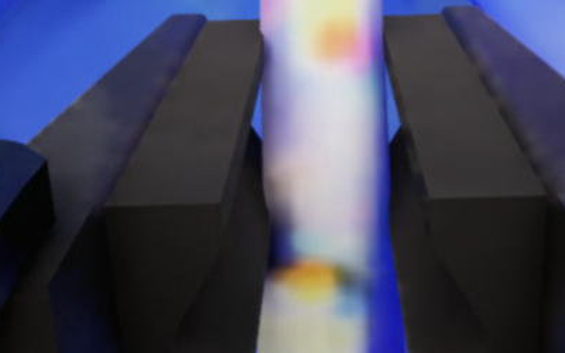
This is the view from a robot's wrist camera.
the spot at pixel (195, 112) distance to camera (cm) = 7
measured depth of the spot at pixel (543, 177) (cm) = 6
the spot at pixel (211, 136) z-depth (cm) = 7
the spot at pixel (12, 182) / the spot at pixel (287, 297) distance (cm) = 5
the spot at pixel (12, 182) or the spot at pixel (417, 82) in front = spot at pixel (12, 182)
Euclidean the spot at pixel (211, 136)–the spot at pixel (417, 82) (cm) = 2
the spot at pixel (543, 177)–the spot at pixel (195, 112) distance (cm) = 3
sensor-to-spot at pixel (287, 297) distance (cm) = 10
